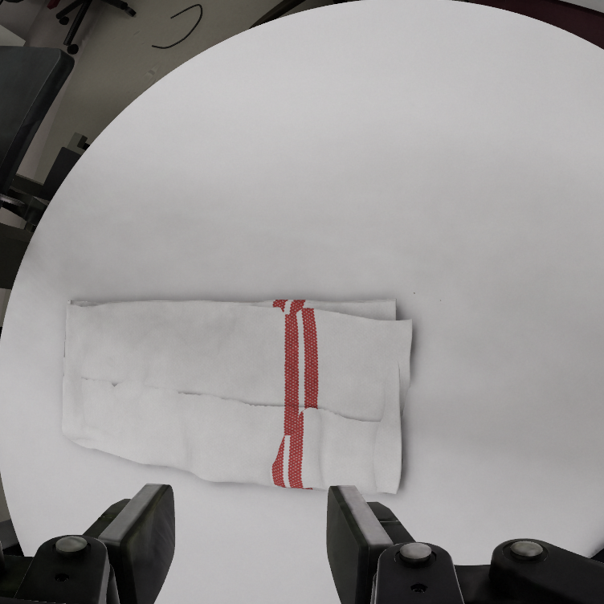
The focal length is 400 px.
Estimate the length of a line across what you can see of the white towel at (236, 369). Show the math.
True span ≈ 14.1 cm
Endpoints: (233, 481), (239, 301)
Span in the image = sqrt((239 - 233)^2 + (481 - 301)^2) = 180 px
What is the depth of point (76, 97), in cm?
151.3
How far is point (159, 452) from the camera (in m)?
0.321
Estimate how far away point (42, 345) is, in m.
0.400
